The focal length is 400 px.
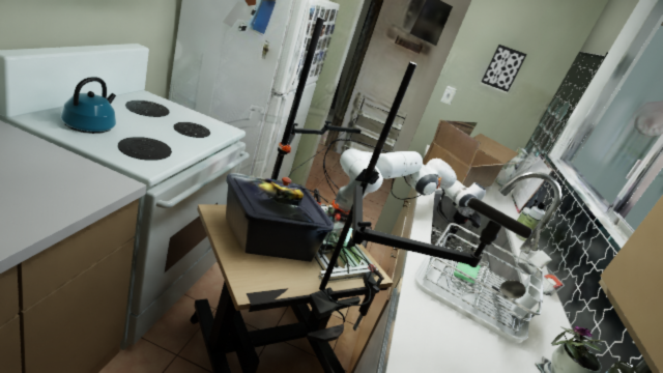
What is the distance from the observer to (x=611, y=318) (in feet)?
4.173

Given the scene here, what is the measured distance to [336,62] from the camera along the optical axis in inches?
118.73

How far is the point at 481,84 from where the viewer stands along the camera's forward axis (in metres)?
2.791

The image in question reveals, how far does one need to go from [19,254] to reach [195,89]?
1647 millimetres

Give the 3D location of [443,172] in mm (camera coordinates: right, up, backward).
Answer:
(519, 65, -1843)

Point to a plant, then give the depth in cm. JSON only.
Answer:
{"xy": [573, 362], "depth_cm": 111.6}

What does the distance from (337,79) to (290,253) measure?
1.879 metres

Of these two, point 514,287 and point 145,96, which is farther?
point 145,96

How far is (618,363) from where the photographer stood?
40.43 inches

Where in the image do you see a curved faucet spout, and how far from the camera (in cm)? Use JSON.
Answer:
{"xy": [512, 183], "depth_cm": 179.6}

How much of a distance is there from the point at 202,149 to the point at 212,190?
0.842ft

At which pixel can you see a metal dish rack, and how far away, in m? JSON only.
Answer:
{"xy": [539, 311], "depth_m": 1.249}

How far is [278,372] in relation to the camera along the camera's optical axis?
1.975 m

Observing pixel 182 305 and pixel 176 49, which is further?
pixel 176 49

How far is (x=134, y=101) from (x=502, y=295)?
1.862 meters

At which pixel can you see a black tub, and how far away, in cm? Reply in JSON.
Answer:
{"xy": [254, 199], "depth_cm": 156.5}

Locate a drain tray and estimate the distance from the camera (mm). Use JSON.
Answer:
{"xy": [443, 298], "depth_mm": 1338}

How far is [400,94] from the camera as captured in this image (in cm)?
118.9

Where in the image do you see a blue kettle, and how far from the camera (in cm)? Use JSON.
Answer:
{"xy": [85, 111], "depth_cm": 154.7}

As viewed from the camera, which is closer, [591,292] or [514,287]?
[514,287]

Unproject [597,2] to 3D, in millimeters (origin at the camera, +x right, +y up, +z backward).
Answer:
(1635, 1131, -2455)

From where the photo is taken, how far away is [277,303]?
1404mm

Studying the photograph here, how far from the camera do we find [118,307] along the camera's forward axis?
1.609m
